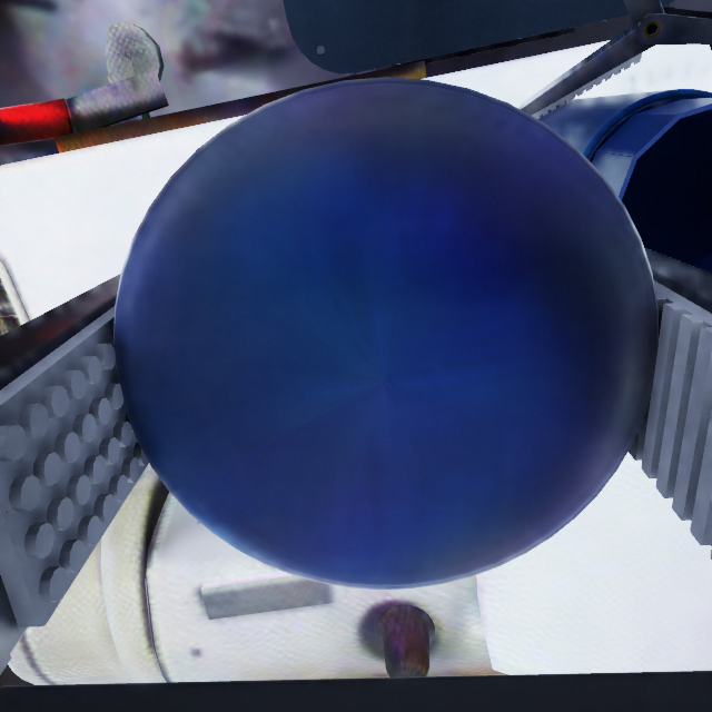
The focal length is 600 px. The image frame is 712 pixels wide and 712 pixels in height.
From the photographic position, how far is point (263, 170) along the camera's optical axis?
63 mm

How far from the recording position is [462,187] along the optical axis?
63 mm

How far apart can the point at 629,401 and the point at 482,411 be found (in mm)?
17

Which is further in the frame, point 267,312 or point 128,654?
point 128,654

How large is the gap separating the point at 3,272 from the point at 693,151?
39.1 centimetres

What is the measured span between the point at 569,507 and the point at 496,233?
0.037 metres

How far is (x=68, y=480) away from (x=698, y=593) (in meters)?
0.202

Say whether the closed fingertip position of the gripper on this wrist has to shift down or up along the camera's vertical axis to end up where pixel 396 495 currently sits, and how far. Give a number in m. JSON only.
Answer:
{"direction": "down", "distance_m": 0.025}

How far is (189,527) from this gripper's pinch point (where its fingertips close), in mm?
166

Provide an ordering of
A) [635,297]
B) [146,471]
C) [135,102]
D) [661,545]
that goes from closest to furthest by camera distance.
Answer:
[635,297]
[661,545]
[146,471]
[135,102]

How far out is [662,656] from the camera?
197mm

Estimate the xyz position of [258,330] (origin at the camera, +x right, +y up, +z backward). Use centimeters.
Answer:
(-1.1, 0.3, -6.9)

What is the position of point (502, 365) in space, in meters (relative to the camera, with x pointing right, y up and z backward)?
(0.017, -0.001, -0.070)

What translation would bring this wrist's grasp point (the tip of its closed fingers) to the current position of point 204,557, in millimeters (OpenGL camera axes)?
(-61, -83, -120)

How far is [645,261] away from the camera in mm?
66

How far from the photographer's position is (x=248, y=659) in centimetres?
22.8

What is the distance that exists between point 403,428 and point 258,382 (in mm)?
18

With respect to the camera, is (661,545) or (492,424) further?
(661,545)

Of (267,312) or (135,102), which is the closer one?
(267,312)

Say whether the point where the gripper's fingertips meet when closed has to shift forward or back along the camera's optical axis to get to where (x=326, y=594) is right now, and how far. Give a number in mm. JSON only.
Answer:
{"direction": "forward", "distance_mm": 113}

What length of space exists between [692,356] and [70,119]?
45.4 cm

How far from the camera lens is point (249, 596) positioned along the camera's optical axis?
0.220 metres

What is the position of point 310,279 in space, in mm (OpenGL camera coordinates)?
(-5, 8, -67)

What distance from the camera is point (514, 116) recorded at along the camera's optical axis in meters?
0.061

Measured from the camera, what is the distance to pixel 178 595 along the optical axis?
22.6 centimetres

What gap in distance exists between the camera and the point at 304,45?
781 mm

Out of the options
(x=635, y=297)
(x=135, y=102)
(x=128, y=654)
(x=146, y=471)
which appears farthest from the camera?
(x=135, y=102)
